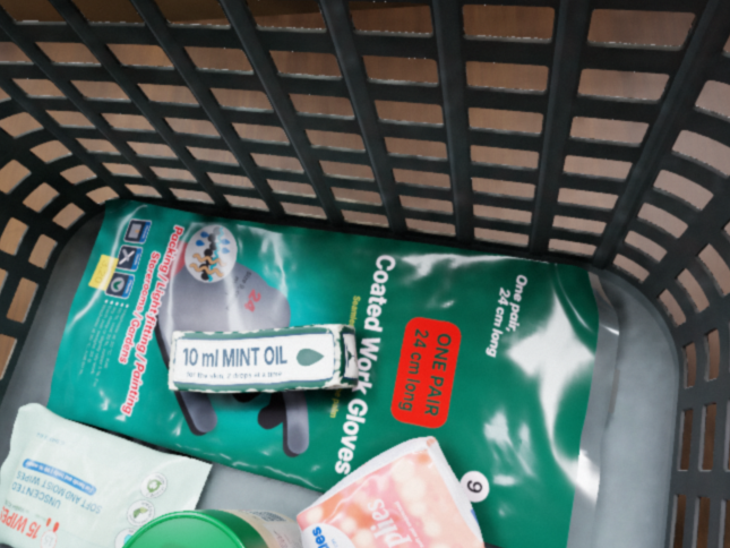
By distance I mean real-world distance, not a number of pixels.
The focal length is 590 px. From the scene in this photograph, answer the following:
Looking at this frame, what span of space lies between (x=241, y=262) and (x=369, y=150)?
0.115 metres

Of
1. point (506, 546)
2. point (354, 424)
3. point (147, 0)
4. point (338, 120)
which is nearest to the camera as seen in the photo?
point (147, 0)

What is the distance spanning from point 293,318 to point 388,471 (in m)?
0.095

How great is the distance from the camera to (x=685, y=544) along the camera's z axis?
0.230 m

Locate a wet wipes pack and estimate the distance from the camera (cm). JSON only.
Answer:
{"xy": [110, 487], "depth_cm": 30.3}

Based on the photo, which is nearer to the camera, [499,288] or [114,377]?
[499,288]

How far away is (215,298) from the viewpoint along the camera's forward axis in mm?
331

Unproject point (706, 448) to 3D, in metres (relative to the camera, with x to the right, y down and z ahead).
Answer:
(0.169, 0.087, 0.295)

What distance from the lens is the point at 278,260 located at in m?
0.323

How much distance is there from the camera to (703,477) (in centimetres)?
22.6

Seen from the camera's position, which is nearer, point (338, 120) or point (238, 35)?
point (238, 35)

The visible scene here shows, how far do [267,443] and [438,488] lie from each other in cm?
9.7

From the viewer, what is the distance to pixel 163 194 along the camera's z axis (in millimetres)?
351

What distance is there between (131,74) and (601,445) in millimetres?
270

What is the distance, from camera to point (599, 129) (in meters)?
0.364

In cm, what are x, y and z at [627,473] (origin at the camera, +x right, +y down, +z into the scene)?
(12.2, 9.3, 27.6)

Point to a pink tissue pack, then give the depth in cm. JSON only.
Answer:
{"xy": [398, 491], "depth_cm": 26.2}

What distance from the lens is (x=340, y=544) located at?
260 millimetres

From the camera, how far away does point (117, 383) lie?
0.332 meters
